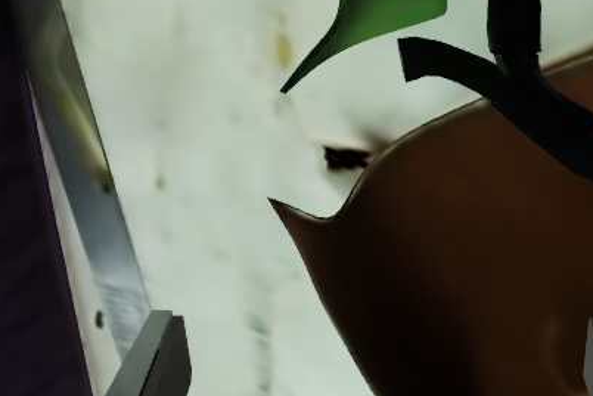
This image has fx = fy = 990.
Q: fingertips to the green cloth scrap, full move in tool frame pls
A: 0.003 metres to the right, then 0.038 metres up, then 0.129 metres forward.
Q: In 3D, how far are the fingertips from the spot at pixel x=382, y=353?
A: 0.134 metres.
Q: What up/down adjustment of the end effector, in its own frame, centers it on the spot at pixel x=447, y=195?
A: 0.036 metres down.
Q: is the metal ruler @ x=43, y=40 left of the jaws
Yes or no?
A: Yes.
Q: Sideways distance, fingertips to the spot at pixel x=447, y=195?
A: 0.020 metres to the right.
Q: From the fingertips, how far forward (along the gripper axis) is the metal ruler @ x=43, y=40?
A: 0.272 metres.
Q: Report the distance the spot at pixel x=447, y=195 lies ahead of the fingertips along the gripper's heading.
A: 0.153 metres.
